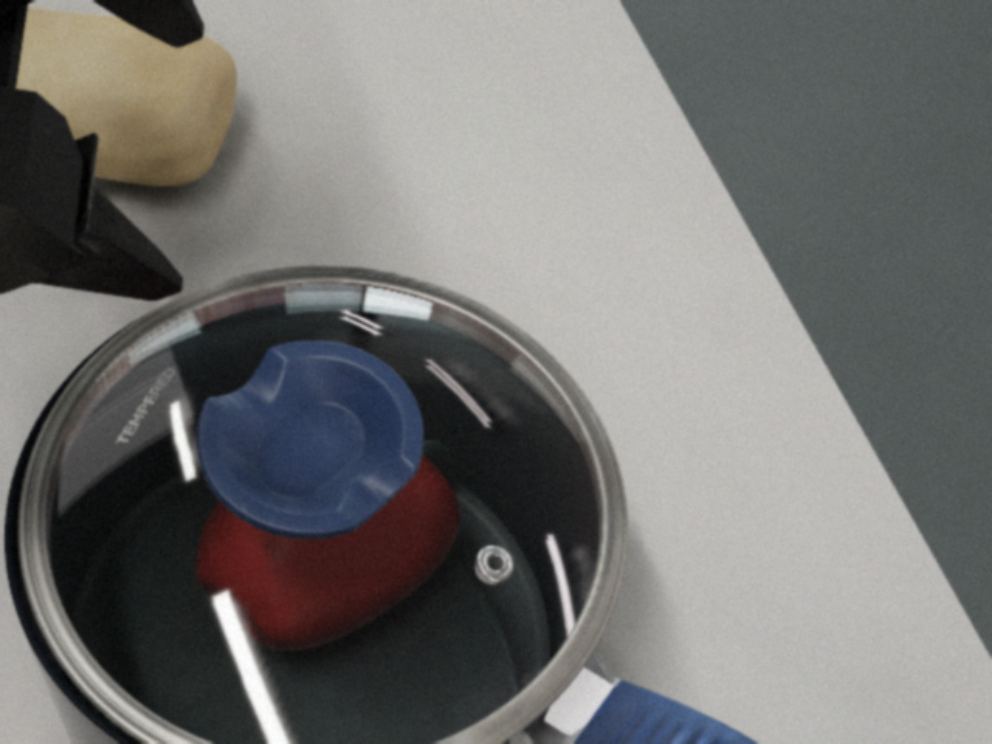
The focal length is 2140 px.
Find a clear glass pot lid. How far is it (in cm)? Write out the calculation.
Pixel: (343, 595)
Edges: (18, 504), (625, 504)
Apparent span = 625 - 18 = 607 px
Actual span ~ 17.0 cm
Depth = focal length * actual span / apparent span = 2140 * 17.0 / 607 = 59.9 cm
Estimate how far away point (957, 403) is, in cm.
166.1
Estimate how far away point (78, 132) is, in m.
0.75
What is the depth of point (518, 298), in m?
0.76
